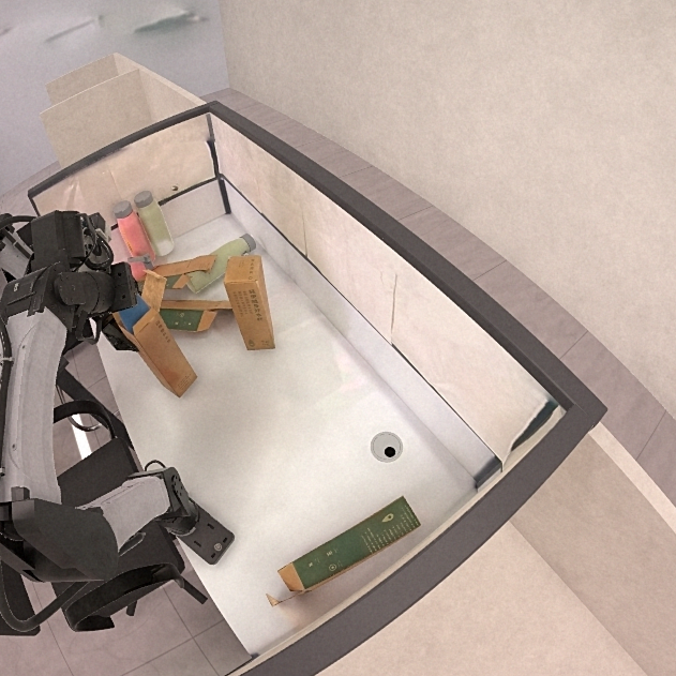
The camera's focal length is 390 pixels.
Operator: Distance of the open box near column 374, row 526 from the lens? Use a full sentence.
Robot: The distance from the camera to the open box near column 374, row 526 is 54.6 centimetres.
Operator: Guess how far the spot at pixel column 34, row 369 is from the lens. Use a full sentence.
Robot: From where the picture was taken, the spot at pixel column 34, row 369 is about 27.9 centimetres away.
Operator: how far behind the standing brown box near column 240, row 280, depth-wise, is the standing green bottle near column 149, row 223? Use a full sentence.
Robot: The range offset of the standing green bottle near column 149, row 223 beyond the standing brown box near column 240, row 280 is 25.1 centimetres.
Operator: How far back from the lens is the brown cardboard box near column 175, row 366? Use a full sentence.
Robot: In camera coordinates, the brown cardboard box near column 175, row 366 has a depth of 71.3 centimetres.
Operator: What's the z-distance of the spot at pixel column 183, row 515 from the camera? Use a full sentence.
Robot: The distance from the camera to the spot at pixel column 183, row 515 is 53.8 centimetres.
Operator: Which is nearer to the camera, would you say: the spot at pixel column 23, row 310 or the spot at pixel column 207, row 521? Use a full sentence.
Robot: When the spot at pixel column 23, row 310 and the spot at pixel column 207, row 521 are compared by distance to the camera, the closer is the spot at pixel column 23, row 310.
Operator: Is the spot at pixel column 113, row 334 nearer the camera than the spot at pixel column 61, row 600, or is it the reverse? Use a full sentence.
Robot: The nearer to the camera, of the spot at pixel column 113, row 334 and the spot at pixel column 61, row 600, is the spot at pixel column 61, row 600.
